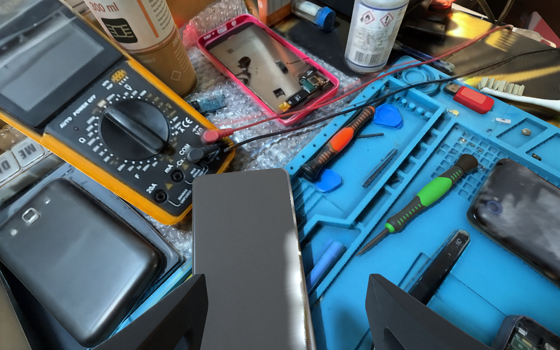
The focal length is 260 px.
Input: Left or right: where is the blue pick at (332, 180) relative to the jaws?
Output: Right
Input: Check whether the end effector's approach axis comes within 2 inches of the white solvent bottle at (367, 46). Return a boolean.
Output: False
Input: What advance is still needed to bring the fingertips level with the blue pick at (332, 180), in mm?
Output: About 138 millimetres
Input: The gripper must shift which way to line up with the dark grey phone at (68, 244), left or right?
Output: Left
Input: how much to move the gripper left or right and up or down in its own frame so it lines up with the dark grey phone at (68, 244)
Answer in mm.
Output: Left 159 millimetres, then down 51 millimetres
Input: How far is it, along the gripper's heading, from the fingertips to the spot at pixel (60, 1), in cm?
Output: About 14.0 centimetres
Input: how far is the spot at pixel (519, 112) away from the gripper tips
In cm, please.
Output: About 28.9 centimetres
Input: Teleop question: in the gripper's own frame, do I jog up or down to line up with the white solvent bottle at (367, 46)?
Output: Up
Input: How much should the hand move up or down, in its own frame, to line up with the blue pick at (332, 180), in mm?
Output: Down 18 millimetres
